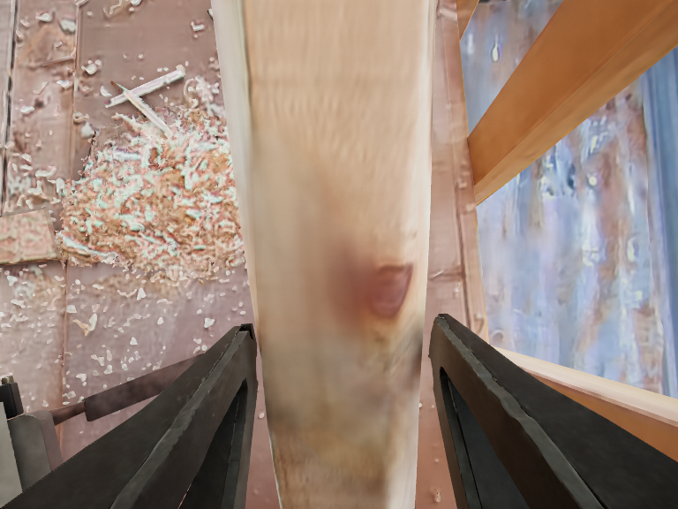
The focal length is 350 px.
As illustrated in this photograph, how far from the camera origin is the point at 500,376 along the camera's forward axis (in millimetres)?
64

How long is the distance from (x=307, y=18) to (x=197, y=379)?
0.073 meters

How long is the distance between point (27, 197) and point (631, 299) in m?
1.036

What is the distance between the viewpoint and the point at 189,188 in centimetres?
30.4

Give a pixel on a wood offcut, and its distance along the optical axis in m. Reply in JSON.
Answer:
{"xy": [26, 237], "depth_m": 0.310}

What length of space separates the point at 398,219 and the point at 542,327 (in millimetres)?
846

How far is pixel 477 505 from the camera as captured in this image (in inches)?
2.91

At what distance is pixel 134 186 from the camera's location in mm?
305

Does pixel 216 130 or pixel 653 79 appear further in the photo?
pixel 653 79

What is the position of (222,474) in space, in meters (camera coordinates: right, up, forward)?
(-0.026, -0.049, 0.079)

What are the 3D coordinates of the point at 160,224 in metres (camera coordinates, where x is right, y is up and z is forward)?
(-0.153, 0.026, 0.303)

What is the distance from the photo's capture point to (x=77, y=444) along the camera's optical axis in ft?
0.952

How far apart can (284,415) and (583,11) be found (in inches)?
9.03

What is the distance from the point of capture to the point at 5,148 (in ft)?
1.076

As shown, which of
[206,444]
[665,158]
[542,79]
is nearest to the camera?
[206,444]

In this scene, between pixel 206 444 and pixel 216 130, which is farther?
pixel 216 130

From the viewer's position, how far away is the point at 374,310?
84 millimetres

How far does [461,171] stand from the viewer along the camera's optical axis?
0.331m
